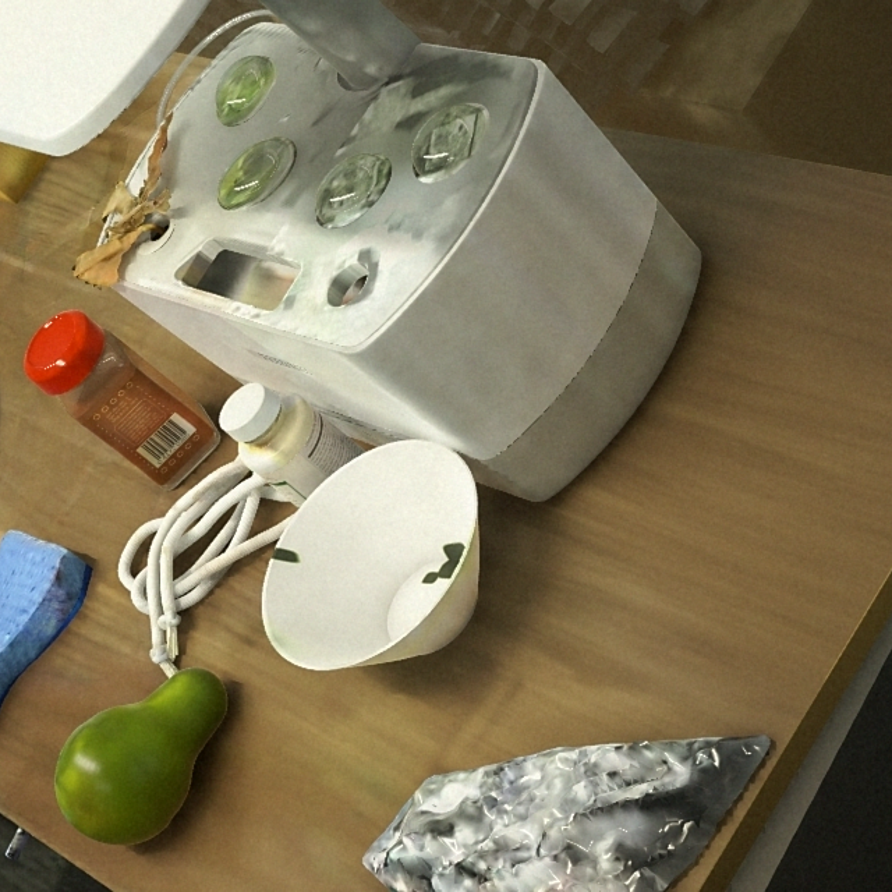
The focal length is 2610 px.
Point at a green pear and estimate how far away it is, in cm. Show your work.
Pixel: (113, 765)
Edge pixels: (91, 838), (173, 674)
Size in pixels = √((173 - 91)² + (838 - 674)²) = 183 px
Actual size ≈ 9.0 cm
Distance from the camera = focal length · actual size / size in pixels = 2610 · 9.0 / 183 = 128.4 cm
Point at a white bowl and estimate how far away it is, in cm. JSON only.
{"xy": [388, 595], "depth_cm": 122.9}
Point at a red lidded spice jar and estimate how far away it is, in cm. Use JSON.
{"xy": [114, 416], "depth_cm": 135.7}
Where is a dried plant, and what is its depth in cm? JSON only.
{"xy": [152, 233], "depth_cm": 127.8}
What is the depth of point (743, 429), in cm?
114.5
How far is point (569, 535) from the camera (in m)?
1.180
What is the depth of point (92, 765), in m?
1.215
